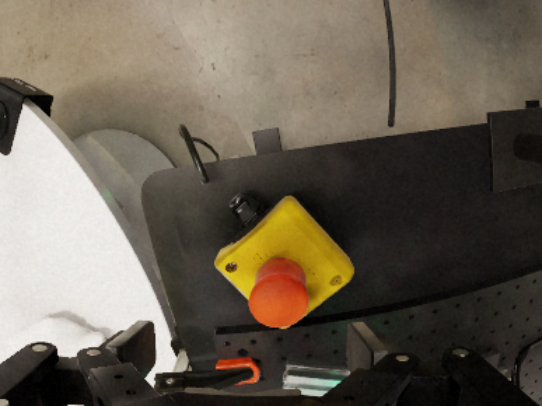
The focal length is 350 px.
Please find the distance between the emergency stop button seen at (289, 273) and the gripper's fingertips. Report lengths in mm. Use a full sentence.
Measured from the fingertips, the emergency stop button seen at (289, 273) is 62 millimetres away.

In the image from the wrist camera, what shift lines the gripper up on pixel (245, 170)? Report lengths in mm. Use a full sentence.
To center pixel (245, 170) on the tool axis, the gripper moves 10 millimetres to the left and 92 millimetres up.

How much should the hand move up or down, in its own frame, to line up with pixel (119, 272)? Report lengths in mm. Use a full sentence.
In the end effector's frame, the vertical correction needed to align with pixel (119, 272) is 20 millimetres down.

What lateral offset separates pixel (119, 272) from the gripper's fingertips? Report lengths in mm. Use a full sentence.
Taken left-right from the claw, pixel (119, 272) is located 174 millimetres to the left.

